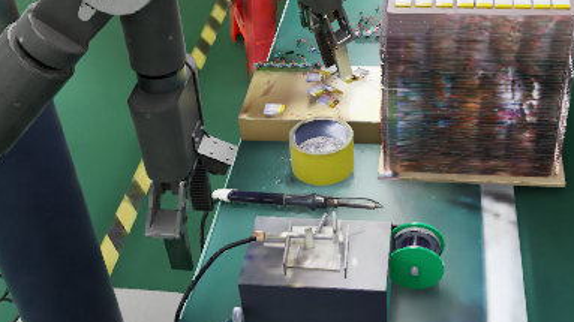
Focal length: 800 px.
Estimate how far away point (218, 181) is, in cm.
227.7
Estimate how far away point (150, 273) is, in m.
2.01
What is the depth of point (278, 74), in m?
1.25
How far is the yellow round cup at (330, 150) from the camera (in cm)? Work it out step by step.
True span ≈ 8.5 cm
Endpoints: (290, 150), (353, 150)
Span in the image = 353 - 290 = 63 px
Distance from the camera = focal length * true span / span in the image = 800 * 8.5 / 63 = 107.9 cm
